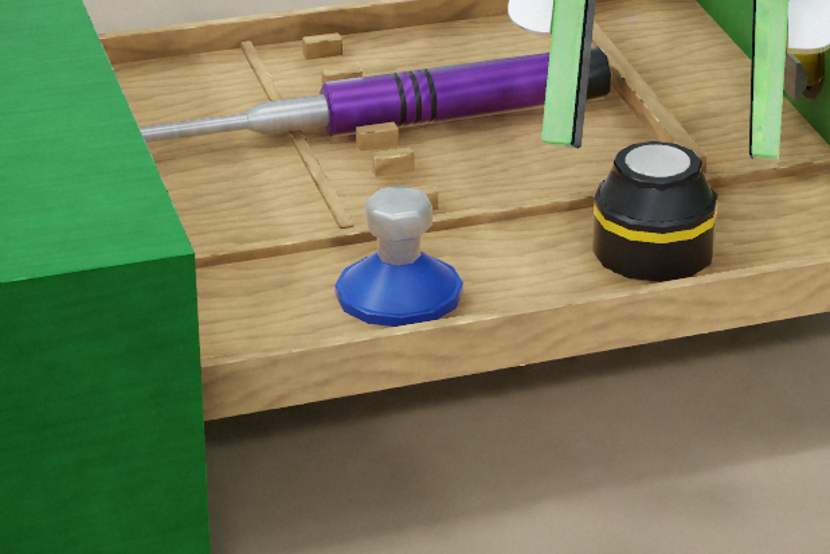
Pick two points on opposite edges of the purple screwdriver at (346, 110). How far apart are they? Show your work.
Physical size ≈ 1.4 cm
Opposite edges: (343, 79), (350, 134)
Size in the image = sqrt((350 - 343)^2 + (134 - 79)^2) = 55 px
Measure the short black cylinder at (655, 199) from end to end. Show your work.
Physical size ≈ 3.3 cm
Opposite edges: (651, 282), (659, 141)
Size in the image = sqrt((659 - 651)^2 + (282 - 141)^2) = 141 px
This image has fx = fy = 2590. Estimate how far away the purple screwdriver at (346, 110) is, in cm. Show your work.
Distance = focal length * physical size / size in the image = 2590 * 1.4 / 55 = 65.9 cm
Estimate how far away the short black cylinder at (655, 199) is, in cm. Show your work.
Distance = focal length * physical size / size in the image = 2590 * 3.3 / 141 = 60.6 cm
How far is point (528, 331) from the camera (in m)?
0.57
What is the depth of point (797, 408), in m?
0.64
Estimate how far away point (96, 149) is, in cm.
56.0
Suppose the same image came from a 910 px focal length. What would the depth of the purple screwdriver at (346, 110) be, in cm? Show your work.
Distance = focal length * physical size / size in the image = 910 * 1.4 / 55 = 23.2 cm
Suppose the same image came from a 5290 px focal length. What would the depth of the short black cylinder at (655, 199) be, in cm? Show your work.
Distance = focal length * physical size / size in the image = 5290 * 3.3 / 141 = 123.8 cm
